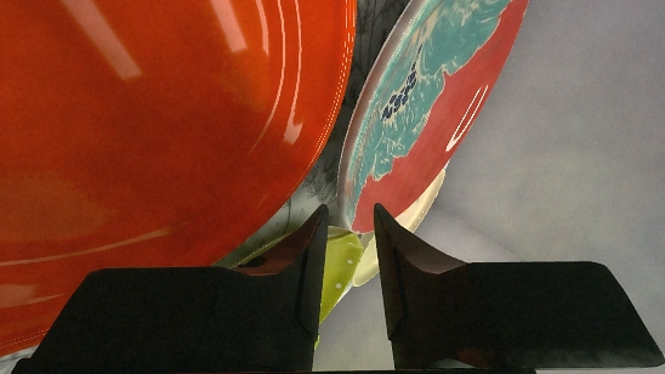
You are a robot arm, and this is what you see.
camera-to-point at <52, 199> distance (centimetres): 7.3
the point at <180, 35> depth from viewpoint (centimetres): 7.0
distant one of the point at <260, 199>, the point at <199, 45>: point at <260, 199>
